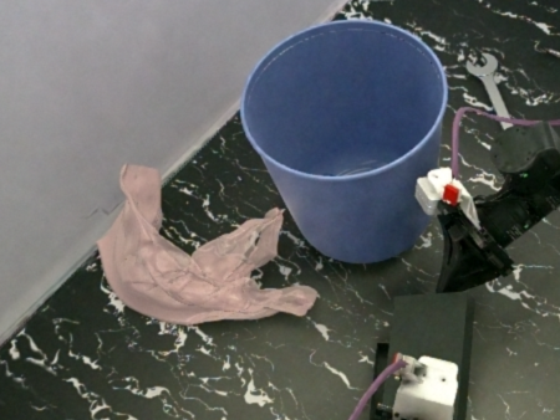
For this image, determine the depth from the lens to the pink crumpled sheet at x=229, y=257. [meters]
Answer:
1.28
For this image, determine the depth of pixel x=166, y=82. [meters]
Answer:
1.39
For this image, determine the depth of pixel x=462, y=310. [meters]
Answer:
1.11
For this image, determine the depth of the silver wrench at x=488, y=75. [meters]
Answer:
1.44
